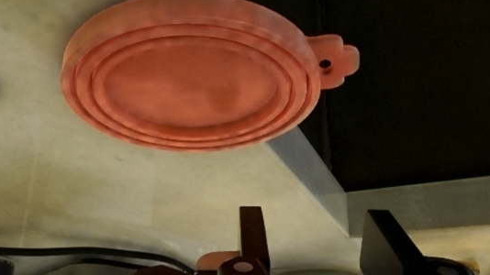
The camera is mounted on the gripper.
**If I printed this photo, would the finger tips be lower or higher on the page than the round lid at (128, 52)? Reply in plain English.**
The finger tips are lower in the photo.

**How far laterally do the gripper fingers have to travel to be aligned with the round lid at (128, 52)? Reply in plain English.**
It's 5.9 cm left.

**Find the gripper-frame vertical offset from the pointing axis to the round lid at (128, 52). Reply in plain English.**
Jog 5.7 cm up.

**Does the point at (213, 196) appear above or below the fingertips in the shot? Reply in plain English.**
In the shot, the point at (213, 196) is above the fingertips.

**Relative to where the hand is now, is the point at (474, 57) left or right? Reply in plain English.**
Confirmed: right.

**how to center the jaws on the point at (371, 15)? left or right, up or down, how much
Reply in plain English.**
11.1 cm right and 5.5 cm up to line up with the point at (371, 15).

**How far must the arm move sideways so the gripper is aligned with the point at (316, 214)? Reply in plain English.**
Something like 3.5 cm right.

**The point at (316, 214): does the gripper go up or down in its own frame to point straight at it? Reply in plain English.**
In the end effector's frame, the vertical direction toward the point at (316, 214) is down.

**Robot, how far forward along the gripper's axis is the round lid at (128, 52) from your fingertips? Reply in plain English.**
Still 1.1 cm.

